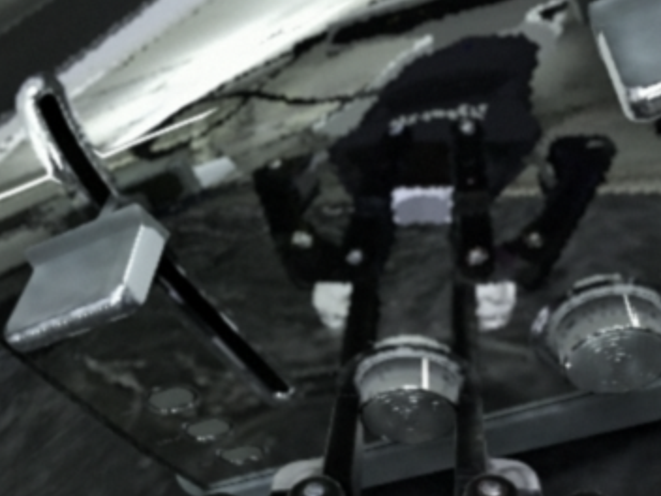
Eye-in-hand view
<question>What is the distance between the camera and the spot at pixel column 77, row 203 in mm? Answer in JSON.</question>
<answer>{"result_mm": 150}</answer>
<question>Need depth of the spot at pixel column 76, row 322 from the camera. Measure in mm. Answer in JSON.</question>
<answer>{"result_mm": 127}</answer>
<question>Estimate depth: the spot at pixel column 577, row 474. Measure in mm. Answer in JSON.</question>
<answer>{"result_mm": 188}</answer>
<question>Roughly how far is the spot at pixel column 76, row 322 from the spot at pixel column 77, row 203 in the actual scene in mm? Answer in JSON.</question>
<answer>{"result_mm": 34}</answer>
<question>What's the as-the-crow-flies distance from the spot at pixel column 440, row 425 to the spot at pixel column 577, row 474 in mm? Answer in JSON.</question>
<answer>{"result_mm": 54}</answer>
